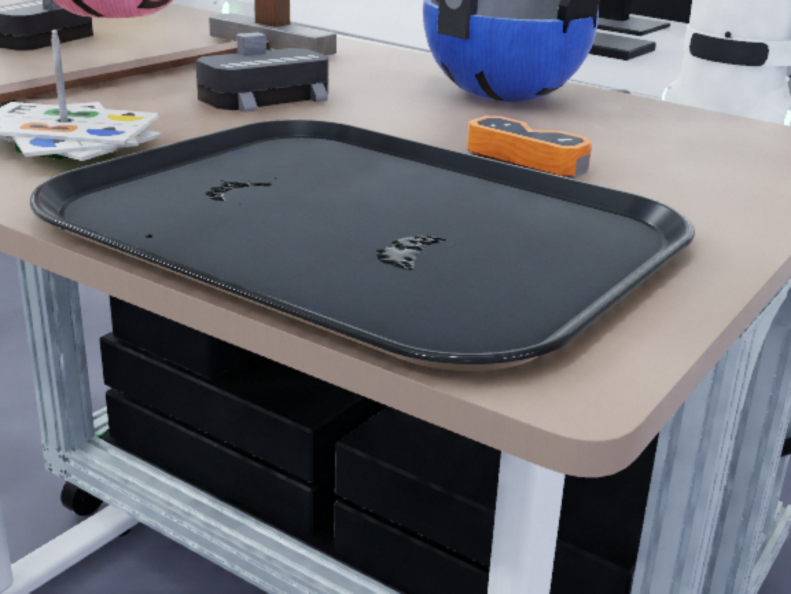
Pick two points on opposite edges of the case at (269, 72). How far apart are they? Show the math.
Actual size ~ 11.2 cm
Opposite edges: (196, 72), (329, 72)
Size in pixels = 329 - 196 = 133 px
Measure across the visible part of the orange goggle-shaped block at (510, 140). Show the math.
Actual size ~ 9.4 cm
Opposite edges: (468, 130), (590, 160)
Size in pixels = sqrt((590 - 468)**2 + (160 - 130)**2) = 126 px
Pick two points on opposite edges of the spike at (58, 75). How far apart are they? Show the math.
Actual size ~ 6.2 cm
Opposite edges: (54, 30), (64, 122)
Size in pixels = sqrt((64 - 54)**2 + (122 - 30)**2) = 93 px
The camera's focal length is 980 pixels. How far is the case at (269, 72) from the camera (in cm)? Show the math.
Distance from the camera = focal length * actual size / size in pixels = 980 * 11.2 / 133 = 82.5 cm
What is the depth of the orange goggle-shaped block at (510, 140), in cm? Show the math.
Distance from the camera = focal length * actual size / size in pixels = 980 * 9.4 / 126 = 73.1 cm
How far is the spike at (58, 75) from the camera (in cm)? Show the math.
Distance from the camera = focal length * actual size / size in pixels = 980 * 6.2 / 93 = 65.3 cm
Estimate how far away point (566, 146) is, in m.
0.692
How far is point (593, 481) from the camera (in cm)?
128.8
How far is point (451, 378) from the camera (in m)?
0.432
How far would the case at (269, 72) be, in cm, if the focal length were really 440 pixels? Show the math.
Distance from the camera = focal length * actual size / size in pixels = 440 * 11.2 / 133 = 37.1 cm
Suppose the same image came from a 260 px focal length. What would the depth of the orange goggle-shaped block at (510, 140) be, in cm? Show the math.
Distance from the camera = focal length * actual size / size in pixels = 260 * 9.4 / 126 = 19.4 cm
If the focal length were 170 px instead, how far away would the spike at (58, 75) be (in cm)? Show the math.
Distance from the camera = focal length * actual size / size in pixels = 170 * 6.2 / 93 = 11.3 cm
